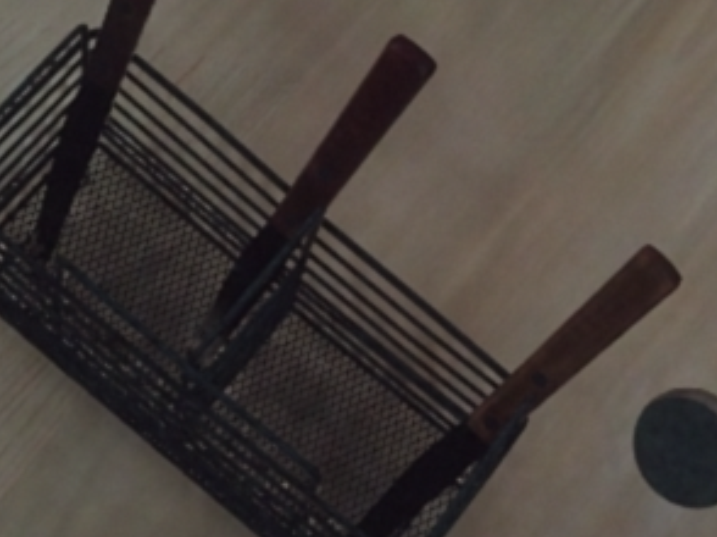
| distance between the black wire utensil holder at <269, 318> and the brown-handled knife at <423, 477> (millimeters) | 81 |
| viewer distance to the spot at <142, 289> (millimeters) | 782 |
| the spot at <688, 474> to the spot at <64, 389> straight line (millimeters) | 759 |
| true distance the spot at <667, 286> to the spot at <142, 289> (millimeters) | 255 |
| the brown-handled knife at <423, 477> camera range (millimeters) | 684 |
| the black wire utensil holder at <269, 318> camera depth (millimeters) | 706 |
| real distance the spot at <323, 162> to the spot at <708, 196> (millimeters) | 256 |
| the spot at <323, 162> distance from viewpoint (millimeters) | 635 |
